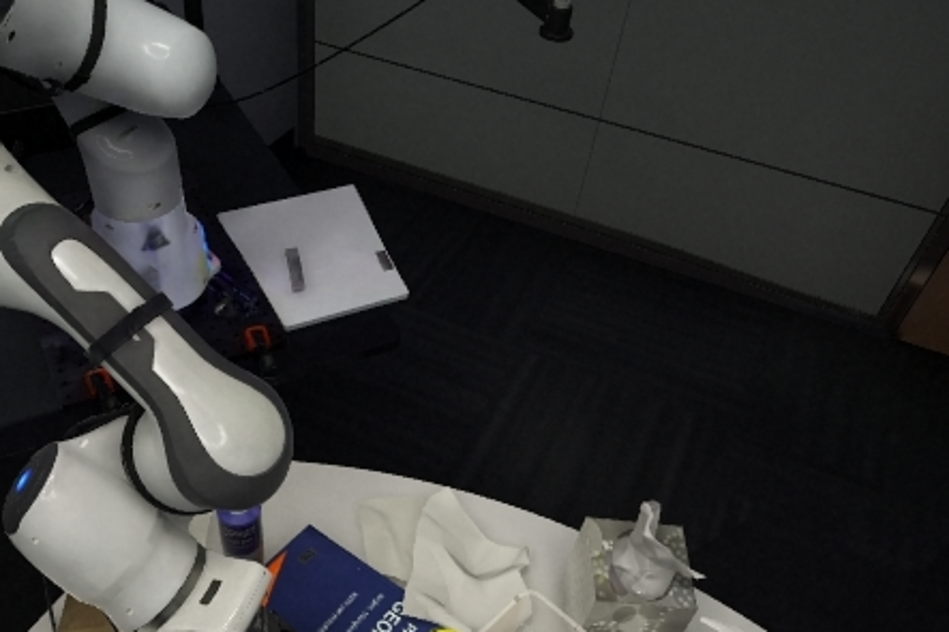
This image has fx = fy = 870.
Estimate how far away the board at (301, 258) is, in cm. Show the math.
Actual size ≈ 21.0 cm
Edge pixels: (250, 273), (378, 237)
Apparent size = √((378 − 250)² + (273 − 237)²) = 133 px
Distance from the camera = focal length × actual size ÷ apparent size = 870 × 21.0 ÷ 133 = 137.4 cm
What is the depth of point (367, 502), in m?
1.177
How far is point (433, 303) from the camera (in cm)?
260.2
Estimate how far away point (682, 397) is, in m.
2.378
